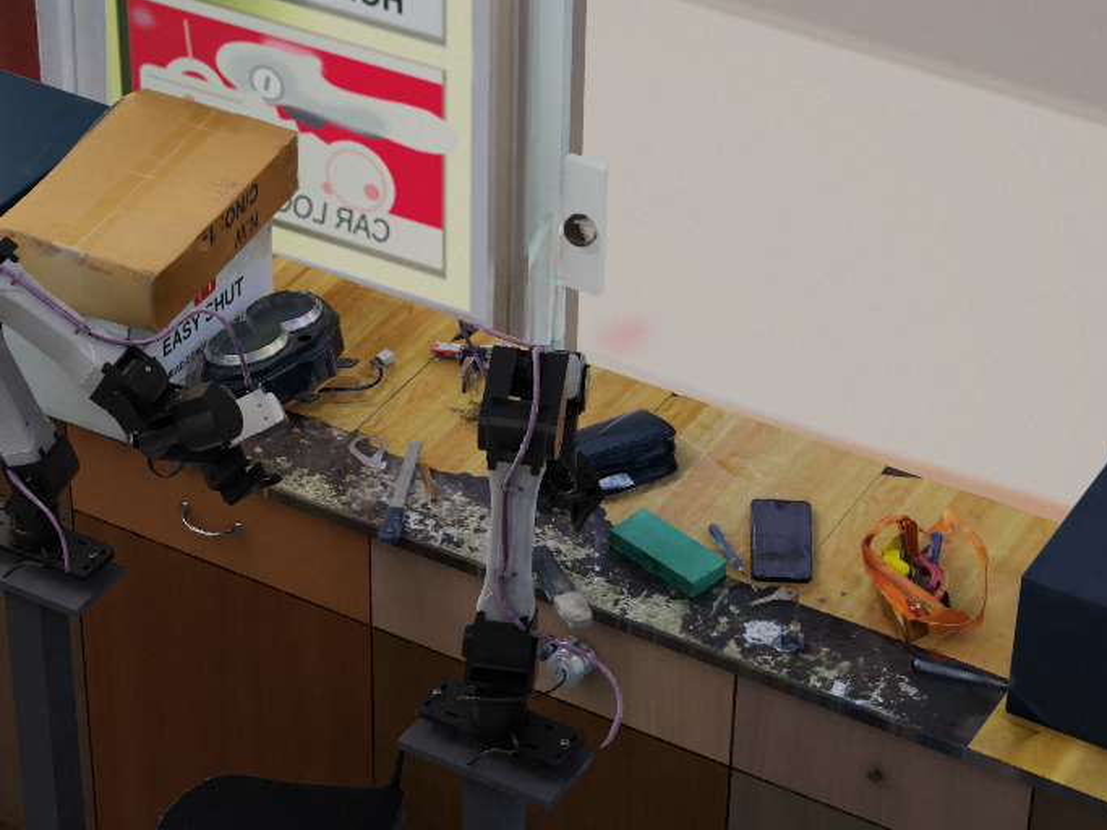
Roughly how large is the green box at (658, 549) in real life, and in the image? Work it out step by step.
True size ≈ 15.4 cm
Endpoints: (617, 524), (716, 585)
Size in pixels = √((716 - 617)² + (585 - 524)²) = 116 px
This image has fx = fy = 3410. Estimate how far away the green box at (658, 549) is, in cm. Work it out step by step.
Depth = focal length · true size / size in pixels = 3410 · 15.4 / 116 = 452.7 cm
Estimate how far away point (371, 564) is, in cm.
446.6
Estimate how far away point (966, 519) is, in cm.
446.1
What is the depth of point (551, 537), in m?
4.406
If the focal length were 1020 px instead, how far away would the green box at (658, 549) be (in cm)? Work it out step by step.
Depth = focal length · true size / size in pixels = 1020 · 15.4 / 116 = 135.4 cm
